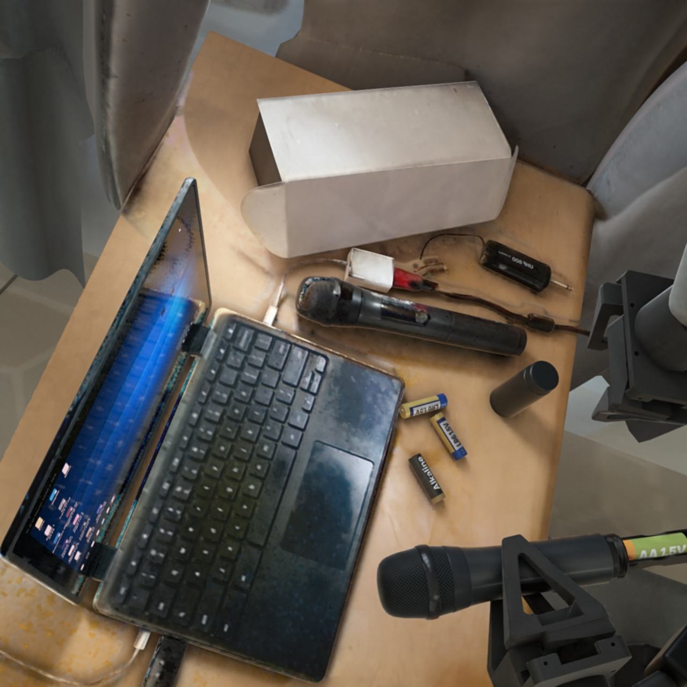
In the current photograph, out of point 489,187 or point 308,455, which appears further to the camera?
point 489,187

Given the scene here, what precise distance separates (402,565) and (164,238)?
0.294 metres

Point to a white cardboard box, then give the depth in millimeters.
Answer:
[366,188], 796 millimeters

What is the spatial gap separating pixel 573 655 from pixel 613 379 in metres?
0.200

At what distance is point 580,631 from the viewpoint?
0.493 meters

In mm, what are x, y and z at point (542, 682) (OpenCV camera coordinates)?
(119, 203, 469)

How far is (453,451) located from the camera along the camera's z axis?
0.788 m

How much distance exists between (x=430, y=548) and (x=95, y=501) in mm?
256

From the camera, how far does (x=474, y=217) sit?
879 mm

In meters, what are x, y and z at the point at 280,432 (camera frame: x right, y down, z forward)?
(-0.059, 0.084, 0.743)

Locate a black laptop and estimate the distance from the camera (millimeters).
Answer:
[202, 518], 693 millimeters

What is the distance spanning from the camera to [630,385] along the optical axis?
0.567 meters

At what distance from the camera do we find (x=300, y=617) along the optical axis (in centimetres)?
68.5

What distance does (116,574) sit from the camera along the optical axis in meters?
0.657

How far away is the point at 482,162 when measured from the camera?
32.84 inches

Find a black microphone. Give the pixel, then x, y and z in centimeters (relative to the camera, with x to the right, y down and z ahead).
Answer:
[401, 582], at (3.9, 16.2, 53.0)

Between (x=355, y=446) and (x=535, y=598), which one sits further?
(x=355, y=446)

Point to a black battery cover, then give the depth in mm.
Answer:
(519,396), 782 mm

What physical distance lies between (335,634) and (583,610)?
0.854 feet

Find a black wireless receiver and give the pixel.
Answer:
(507, 263)

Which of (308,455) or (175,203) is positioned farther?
(308,455)

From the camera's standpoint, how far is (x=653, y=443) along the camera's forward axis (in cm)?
172.3
